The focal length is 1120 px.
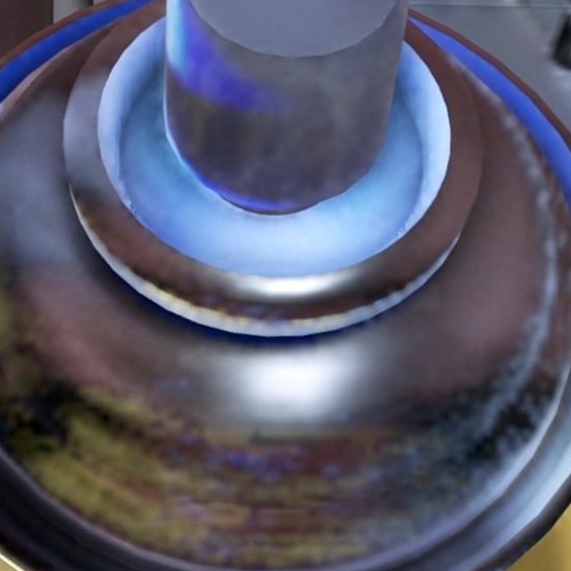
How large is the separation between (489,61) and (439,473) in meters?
0.05

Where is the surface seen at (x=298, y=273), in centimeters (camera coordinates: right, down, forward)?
(0.1, -0.1, 8.4)

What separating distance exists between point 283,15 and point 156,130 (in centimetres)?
2.3

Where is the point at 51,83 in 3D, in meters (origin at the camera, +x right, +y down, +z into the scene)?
(-0.020, -0.017, 0.095)

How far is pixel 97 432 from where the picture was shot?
0.09m

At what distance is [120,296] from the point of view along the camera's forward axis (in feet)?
0.28

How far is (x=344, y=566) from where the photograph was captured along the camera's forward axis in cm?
9.1

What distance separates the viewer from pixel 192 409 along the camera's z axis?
0.272 feet

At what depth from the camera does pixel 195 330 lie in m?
0.08

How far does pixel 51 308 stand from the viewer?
0.280ft

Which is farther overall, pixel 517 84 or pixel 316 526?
pixel 517 84

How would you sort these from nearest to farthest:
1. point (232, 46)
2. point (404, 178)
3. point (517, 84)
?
1. point (232, 46)
2. point (404, 178)
3. point (517, 84)

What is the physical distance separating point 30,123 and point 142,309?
0.02m

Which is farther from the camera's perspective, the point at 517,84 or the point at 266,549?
the point at 517,84

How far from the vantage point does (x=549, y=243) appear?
0.316 ft

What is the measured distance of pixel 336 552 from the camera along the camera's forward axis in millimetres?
89

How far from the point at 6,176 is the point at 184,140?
2.0 centimetres
